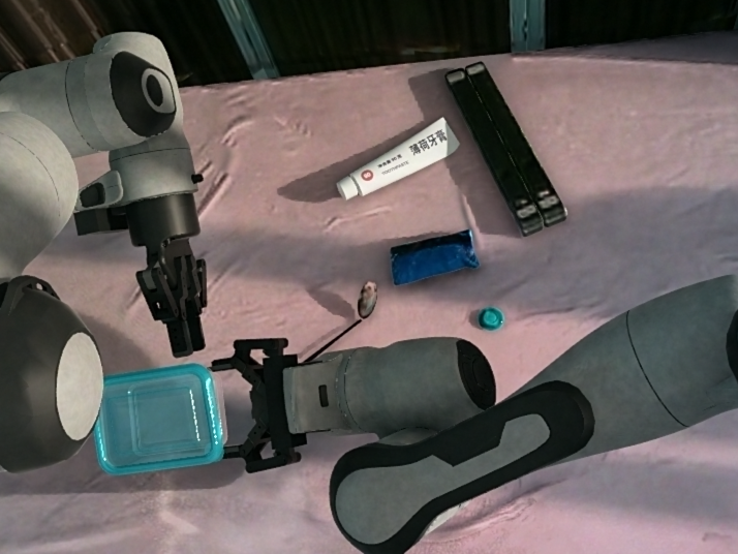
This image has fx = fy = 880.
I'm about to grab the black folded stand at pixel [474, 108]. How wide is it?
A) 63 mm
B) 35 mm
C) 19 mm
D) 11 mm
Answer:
A
